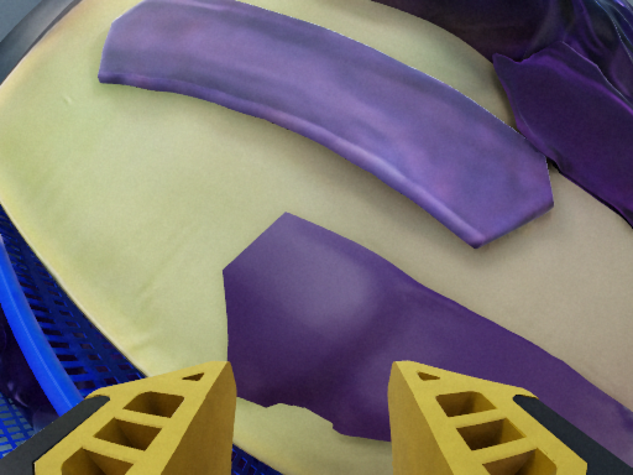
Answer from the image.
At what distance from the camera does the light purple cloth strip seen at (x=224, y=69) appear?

~9.4 inches

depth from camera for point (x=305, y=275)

~8.0 inches

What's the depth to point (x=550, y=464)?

~1.2 inches

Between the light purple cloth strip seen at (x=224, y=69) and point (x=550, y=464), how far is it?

~11.5 inches

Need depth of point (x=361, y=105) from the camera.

~9.0 inches

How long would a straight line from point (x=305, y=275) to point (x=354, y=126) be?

~4.4 inches

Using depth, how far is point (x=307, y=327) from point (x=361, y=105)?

~6.4 inches

